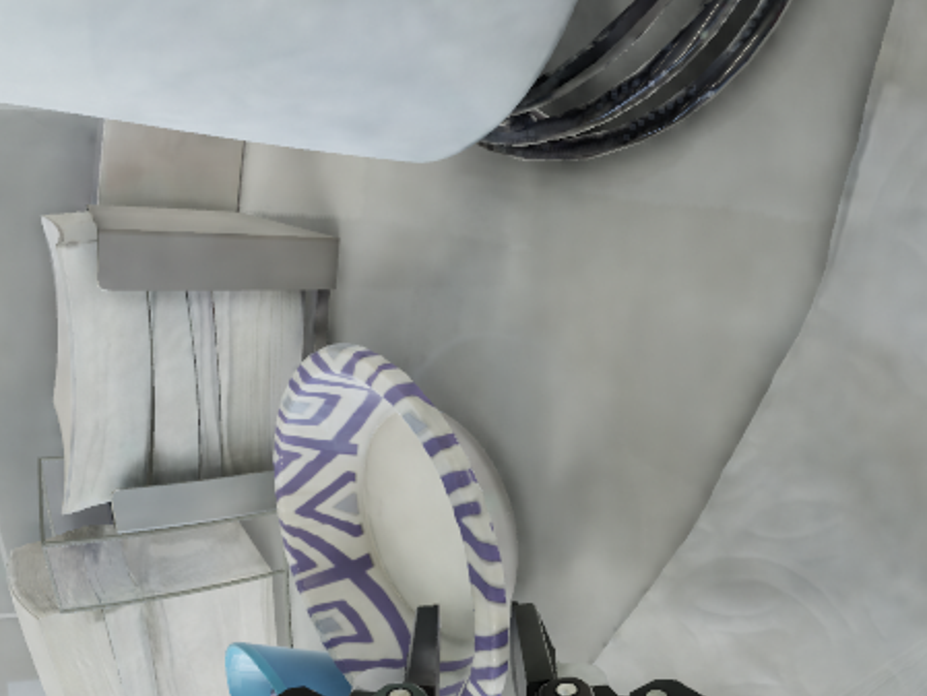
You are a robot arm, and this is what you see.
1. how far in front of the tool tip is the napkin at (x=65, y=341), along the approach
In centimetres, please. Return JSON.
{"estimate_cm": 13}
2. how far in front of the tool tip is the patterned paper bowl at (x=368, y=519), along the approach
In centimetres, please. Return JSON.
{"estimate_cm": 10}
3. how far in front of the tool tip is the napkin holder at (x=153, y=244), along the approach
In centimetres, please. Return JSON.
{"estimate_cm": 6}
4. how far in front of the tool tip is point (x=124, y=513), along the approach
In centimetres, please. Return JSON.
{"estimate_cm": 7}
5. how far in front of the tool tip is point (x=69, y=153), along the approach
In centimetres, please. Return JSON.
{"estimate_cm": 17}
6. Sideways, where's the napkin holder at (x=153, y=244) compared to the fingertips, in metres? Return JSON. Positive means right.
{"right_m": -0.13}
